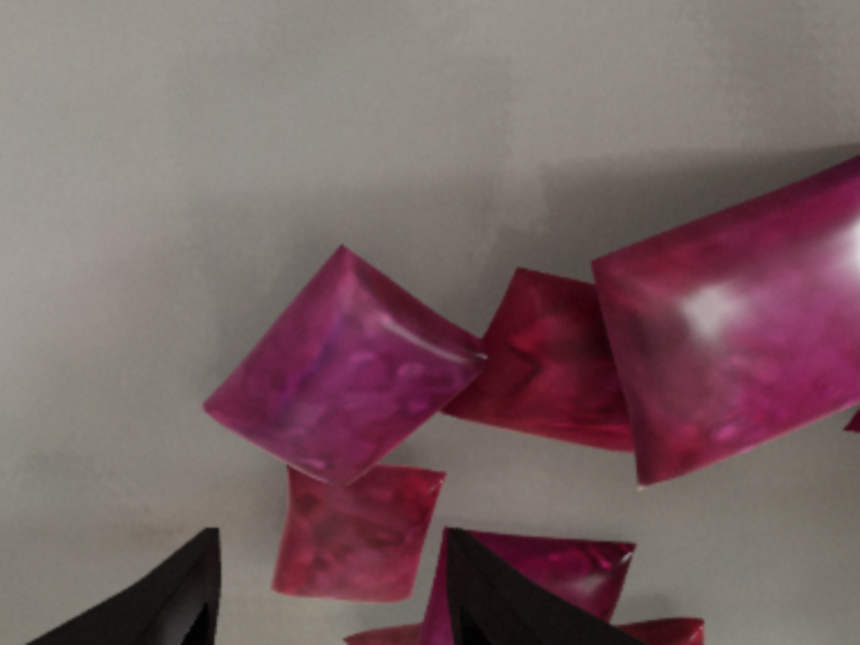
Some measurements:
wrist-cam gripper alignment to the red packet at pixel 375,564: 0.009 metres to the right, 0.008 metres down
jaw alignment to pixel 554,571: 0.050 metres to the right, 0.015 metres down
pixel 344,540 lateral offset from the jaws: 0.002 metres to the right
